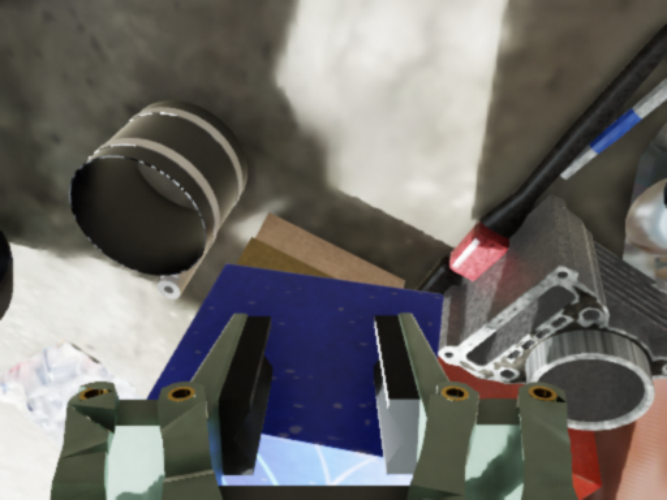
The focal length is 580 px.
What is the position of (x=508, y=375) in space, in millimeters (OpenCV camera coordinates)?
(116, 84, 385)

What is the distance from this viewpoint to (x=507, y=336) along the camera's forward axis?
37.7 centimetres

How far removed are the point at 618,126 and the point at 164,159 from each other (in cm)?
26.4

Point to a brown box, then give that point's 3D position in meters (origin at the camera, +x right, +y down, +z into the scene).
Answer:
(278,229), at (-0.041, -0.015, 0.428)

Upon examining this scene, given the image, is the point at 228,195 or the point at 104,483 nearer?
the point at 104,483

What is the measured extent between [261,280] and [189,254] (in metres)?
0.189

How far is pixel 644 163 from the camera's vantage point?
347mm

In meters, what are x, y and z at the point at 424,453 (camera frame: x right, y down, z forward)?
(0.017, 0.038, 0.109)

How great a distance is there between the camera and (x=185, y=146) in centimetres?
35.9

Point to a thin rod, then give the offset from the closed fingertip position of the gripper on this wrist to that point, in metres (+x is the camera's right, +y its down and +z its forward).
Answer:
(603, 142), offset (0.161, -0.094, 0.152)

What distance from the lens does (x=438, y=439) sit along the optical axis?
113 millimetres

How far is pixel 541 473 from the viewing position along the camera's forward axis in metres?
0.106

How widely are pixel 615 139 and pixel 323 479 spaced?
10.52 inches

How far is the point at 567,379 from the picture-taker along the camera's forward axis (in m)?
0.395

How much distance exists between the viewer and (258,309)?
0.697 ft

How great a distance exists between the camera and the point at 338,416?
175 millimetres

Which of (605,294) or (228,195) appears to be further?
(228,195)

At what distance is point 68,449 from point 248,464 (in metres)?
0.046

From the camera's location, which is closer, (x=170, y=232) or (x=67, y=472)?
(x=67, y=472)
